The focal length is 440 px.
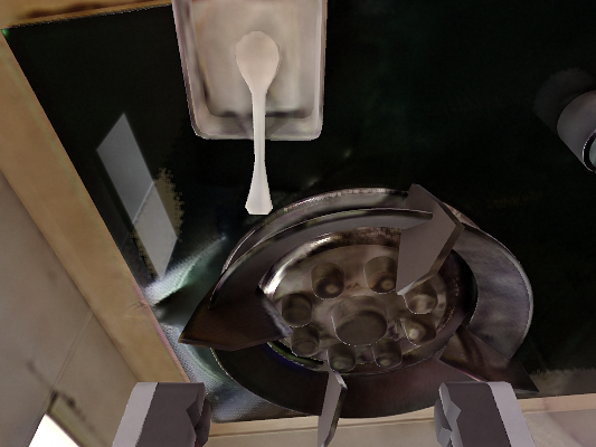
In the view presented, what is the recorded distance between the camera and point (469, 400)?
9.3cm

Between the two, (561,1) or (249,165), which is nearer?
(561,1)

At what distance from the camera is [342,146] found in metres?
0.282

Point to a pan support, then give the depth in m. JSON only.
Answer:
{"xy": [508, 306], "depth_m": 0.320}

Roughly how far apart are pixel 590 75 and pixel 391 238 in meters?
0.157

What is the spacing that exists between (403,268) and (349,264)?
53 mm

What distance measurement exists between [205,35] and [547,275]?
1.026ft

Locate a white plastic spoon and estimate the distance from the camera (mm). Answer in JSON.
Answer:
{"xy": [255, 65], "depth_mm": 220}

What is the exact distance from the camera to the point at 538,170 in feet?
0.952

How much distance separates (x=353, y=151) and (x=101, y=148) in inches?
6.33

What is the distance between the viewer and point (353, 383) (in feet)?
1.322

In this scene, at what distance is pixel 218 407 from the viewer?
18.99 inches

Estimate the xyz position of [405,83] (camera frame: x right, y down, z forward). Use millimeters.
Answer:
(63, -82, 255)

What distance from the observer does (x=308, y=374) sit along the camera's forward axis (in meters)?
0.396

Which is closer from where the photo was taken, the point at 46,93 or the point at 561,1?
the point at 561,1

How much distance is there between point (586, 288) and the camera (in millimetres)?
361

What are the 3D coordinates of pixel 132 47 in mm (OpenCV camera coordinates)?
(-91, -97, 246)

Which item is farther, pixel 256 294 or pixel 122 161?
pixel 256 294

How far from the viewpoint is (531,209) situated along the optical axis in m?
0.311
